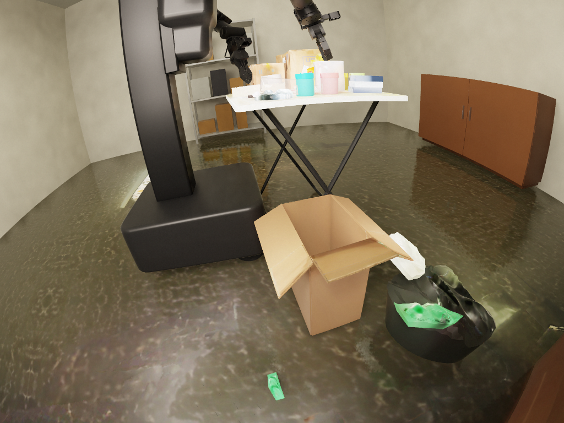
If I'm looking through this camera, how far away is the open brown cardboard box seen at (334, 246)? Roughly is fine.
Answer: That's 99 cm.
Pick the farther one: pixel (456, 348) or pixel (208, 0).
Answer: My answer is pixel (208, 0).
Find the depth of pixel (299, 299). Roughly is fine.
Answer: It's about 89 cm away.
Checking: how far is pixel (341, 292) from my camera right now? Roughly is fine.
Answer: Around 73 cm.
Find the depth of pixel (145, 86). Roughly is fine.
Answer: It's 84 cm away.
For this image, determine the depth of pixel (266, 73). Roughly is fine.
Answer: Maybe 124 cm.
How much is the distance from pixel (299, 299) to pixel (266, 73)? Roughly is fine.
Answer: 111 cm or so.
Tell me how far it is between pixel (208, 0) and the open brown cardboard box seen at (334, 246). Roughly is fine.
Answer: approx 107 cm
